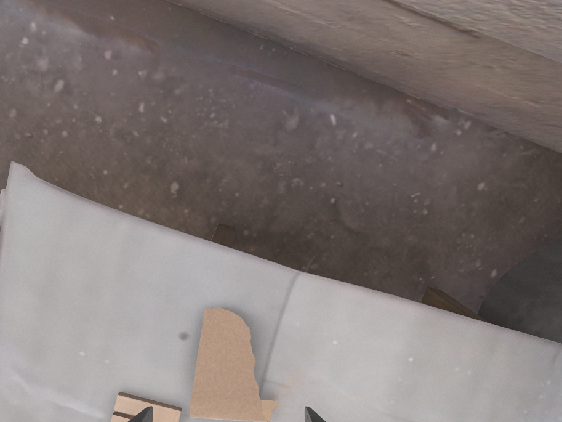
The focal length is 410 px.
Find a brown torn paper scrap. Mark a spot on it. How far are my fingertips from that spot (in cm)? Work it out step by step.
Where the fingertips would meet: at (230, 409), depth ≈ 17.9 cm
Brown torn paper scrap: at (224, 333), depth ≈ 19.9 cm
Ahead = object depth - fingertip depth = 19.9 - 17.9 = 2.0 cm
Right of the fingertips ≈ -0.4 cm
Down from the fingertips ≈ -3.0 cm
Distance = √(ahead² + right² + down²) = √(2.0² + (-0.4)² + (-3.0)²) = 3.6 cm
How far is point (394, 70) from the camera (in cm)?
74.1
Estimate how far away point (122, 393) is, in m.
0.214
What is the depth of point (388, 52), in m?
0.664
